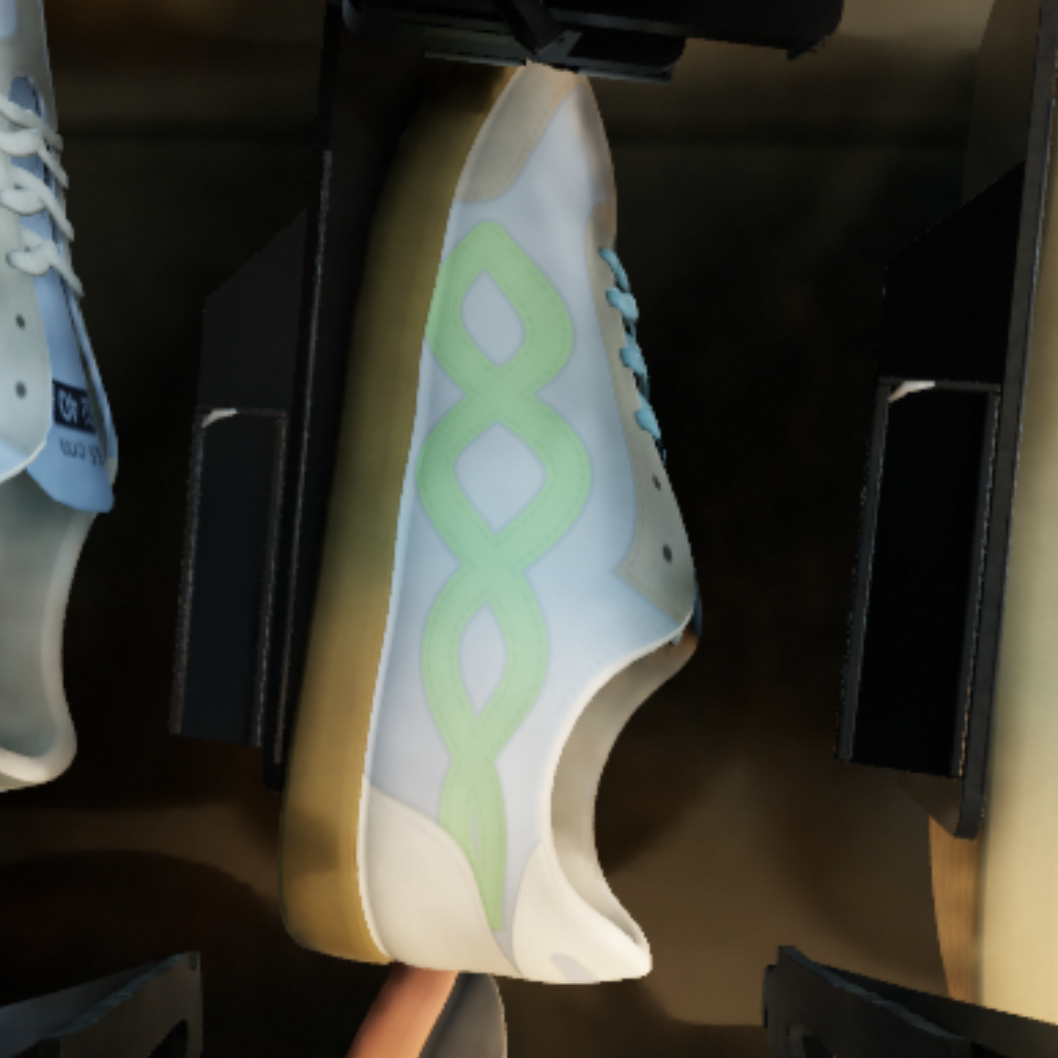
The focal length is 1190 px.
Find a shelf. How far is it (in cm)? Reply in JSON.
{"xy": [930, 607], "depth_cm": 22.9}
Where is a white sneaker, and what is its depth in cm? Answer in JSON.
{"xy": [511, 568], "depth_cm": 26.6}
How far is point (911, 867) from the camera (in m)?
0.365
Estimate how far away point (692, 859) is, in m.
0.382
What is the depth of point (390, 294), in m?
0.279
